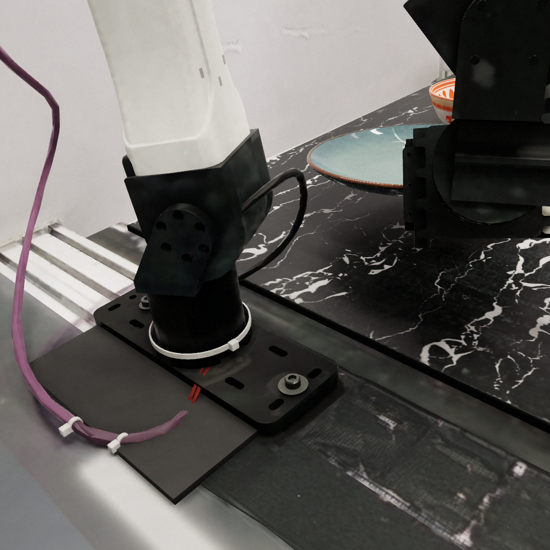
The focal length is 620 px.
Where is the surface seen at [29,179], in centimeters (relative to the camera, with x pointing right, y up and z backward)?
(-25.4, 9.9, -64.3)

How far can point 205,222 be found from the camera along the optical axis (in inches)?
13.37

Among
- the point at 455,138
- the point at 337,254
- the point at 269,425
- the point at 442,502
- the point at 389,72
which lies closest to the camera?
the point at 455,138

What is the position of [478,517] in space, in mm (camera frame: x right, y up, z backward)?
(102, -121, -311)

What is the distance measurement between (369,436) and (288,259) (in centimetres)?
21.8

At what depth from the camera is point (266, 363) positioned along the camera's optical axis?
0.409 m

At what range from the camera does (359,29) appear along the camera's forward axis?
91.9cm

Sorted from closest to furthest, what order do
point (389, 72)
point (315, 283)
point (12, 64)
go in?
point (12, 64) → point (315, 283) → point (389, 72)

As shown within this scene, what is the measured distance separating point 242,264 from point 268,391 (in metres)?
0.186

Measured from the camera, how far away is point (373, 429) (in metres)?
0.368

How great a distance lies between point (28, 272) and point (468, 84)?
461 mm

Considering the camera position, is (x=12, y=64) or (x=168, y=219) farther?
(x=12, y=64)

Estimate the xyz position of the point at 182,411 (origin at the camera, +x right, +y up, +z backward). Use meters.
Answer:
(-0.058, -0.085, -0.389)

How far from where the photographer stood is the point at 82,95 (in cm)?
65.6

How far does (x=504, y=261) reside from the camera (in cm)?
50.7

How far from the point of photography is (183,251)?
352 mm

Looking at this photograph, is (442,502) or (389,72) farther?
(389,72)

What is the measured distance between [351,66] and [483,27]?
71.4 centimetres

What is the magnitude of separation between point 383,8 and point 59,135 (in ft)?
1.816

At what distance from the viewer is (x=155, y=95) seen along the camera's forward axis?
0.323 m

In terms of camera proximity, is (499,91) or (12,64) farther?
(12,64)

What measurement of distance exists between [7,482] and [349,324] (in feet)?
0.805

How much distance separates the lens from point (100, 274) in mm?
567
